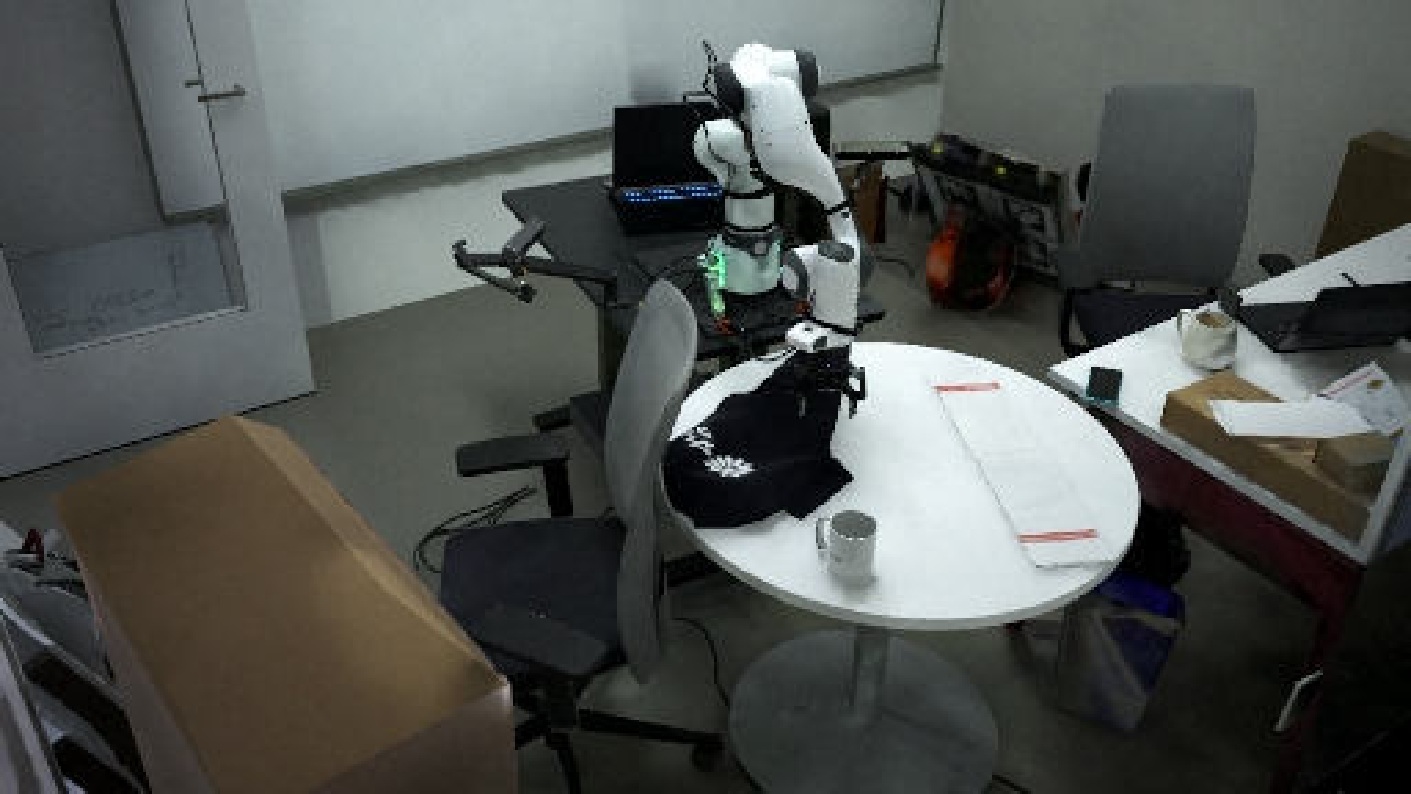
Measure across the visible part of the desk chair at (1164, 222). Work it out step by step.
Actual size ≈ 46.4 cm
Edges: (1083, 214), (1245, 230)
Size in pixels = sqrt((1245 - 1083)^2 + (230 - 214)^2) = 163 px
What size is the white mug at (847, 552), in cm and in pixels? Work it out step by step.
Actual size ≈ 12.3 cm
Edges: (847, 510), (847, 583)
Size in pixels = 583 - 510 = 73 px
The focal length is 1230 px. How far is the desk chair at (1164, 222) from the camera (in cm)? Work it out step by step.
Distance = focal length * actual size / size in pixels = 1230 * 46.4 / 163 = 350.1 cm
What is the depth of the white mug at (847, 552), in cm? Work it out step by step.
Distance = focal length * actual size / size in pixels = 1230 * 12.3 / 73 = 207.2 cm
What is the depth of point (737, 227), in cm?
278.0
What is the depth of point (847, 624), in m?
3.078
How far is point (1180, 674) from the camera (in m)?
2.952
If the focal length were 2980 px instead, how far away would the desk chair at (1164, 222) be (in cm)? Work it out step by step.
Distance = focal length * actual size / size in pixels = 2980 * 46.4 / 163 = 848.3 cm
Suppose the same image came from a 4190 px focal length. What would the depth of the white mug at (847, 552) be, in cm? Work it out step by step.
Distance = focal length * actual size / size in pixels = 4190 * 12.3 / 73 = 706.0 cm
